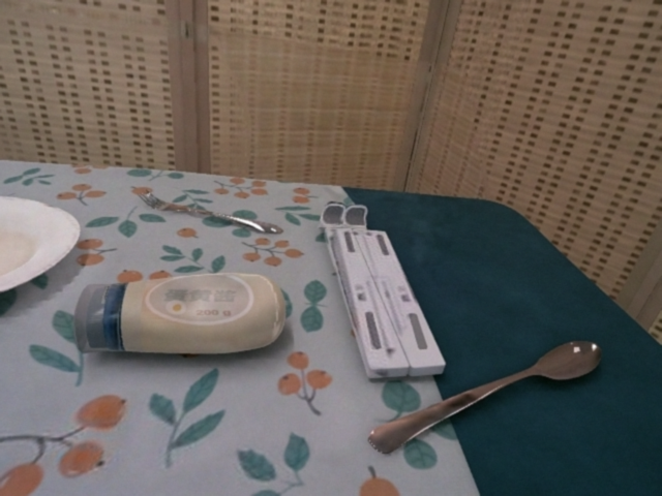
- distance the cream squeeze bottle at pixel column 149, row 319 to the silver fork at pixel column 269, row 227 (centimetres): 22.9
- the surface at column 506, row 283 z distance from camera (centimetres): 48.3
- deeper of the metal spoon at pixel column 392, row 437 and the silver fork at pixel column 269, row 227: silver fork
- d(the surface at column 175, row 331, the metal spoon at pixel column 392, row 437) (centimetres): 16.6
